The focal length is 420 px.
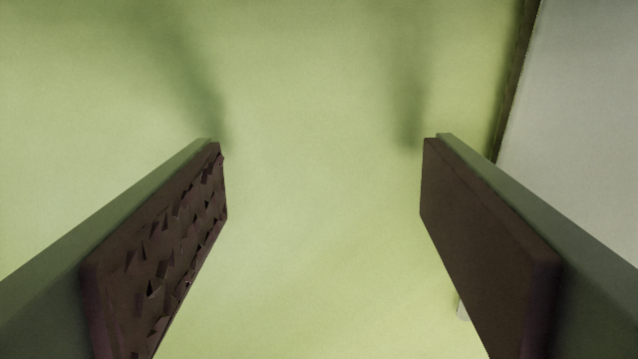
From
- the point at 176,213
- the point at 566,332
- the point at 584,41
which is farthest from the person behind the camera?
the point at 584,41

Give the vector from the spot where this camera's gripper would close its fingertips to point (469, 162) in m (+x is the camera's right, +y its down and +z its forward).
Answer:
(0.025, -0.003, -0.024)

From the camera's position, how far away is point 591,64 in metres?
0.090

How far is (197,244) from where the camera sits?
78mm

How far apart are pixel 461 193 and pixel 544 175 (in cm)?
5.7

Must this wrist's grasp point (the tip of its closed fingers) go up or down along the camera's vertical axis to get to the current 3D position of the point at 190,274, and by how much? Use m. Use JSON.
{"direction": "down", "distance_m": 0.017}

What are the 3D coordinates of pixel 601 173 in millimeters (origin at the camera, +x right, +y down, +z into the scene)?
(75, -2, 110)

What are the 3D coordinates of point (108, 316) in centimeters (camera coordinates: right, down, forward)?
(-2.4, 1.5, 4.7)

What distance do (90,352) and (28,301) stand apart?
1.2 centimetres

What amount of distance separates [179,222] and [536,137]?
0.283 feet

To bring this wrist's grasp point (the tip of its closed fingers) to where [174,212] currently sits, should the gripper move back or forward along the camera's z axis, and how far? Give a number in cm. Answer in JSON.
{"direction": "back", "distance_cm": 3.2}

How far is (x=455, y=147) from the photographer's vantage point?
0.271 feet

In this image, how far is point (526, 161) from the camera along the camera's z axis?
108 mm

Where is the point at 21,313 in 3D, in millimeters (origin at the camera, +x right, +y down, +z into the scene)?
(-26, 12, 37)

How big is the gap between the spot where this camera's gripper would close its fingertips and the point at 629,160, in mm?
79

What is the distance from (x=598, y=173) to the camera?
11.0cm

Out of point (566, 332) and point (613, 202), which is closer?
point (566, 332)

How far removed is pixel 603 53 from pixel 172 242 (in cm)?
9.5

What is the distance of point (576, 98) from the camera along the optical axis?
0.314 ft

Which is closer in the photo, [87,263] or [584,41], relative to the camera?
[87,263]

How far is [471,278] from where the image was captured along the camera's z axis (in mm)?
63

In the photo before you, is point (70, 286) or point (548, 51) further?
point (548, 51)

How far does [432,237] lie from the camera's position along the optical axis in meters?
0.087

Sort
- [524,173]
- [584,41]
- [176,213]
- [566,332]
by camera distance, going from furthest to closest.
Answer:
[524,173] > [584,41] > [176,213] > [566,332]

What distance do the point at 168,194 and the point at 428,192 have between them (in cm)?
5.3

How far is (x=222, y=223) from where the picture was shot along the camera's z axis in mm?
97

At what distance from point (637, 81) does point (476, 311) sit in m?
0.071
